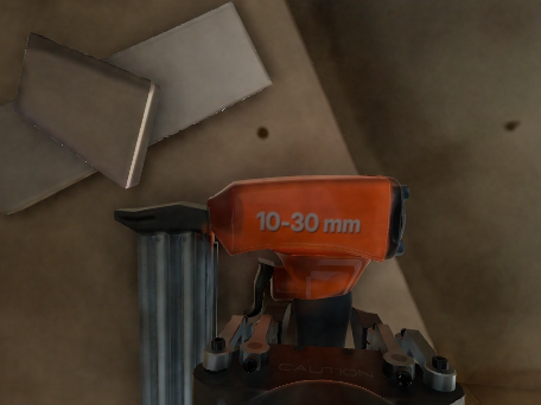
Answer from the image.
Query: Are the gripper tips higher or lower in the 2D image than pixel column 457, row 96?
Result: lower
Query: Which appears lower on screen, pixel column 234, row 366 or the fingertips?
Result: pixel column 234, row 366
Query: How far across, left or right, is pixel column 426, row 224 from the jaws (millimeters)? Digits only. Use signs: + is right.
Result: 115
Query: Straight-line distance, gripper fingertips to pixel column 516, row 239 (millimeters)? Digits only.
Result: 210
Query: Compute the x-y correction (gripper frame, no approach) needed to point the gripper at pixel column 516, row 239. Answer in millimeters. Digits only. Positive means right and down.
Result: (186, -43)
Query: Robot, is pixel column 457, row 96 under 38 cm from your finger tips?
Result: yes
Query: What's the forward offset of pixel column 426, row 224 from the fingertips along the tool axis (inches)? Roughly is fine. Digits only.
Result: 5
